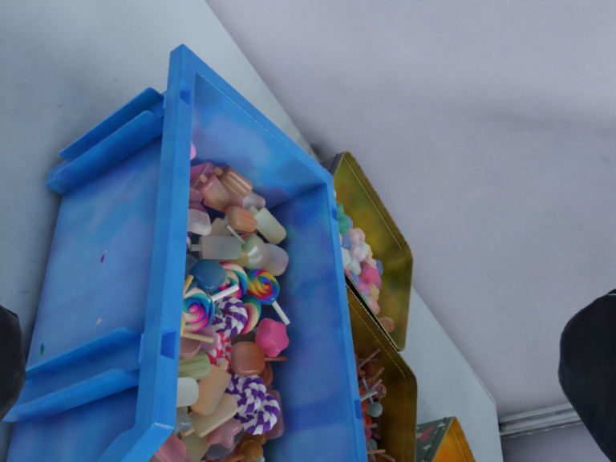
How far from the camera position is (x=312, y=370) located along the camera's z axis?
32.6 centimetres

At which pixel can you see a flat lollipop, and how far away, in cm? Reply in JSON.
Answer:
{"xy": [245, 362], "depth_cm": 31.1}

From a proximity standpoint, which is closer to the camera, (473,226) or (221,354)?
(221,354)

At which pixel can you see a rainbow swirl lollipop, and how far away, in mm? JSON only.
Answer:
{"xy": [253, 303], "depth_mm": 329}

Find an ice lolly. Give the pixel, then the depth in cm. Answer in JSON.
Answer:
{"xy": [244, 188], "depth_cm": 36.3}

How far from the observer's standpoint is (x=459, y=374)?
2.719ft

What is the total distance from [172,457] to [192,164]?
18.4 cm

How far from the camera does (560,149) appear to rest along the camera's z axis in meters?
0.642

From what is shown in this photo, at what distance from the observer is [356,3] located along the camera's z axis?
573 mm

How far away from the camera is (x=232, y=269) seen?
32.5cm

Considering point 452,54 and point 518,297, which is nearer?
point 452,54

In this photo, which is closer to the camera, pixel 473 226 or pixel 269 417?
pixel 269 417

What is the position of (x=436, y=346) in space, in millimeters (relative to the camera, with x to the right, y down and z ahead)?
(188, 168, 791)

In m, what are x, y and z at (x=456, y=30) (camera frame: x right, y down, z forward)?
(0.158, -0.213, 0.574)

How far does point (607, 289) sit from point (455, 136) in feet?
1.090

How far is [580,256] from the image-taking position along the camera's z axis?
734mm

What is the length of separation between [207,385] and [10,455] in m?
0.095

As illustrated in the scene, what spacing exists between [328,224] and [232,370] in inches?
4.53

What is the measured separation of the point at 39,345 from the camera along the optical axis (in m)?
0.271

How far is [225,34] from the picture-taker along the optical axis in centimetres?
59.2
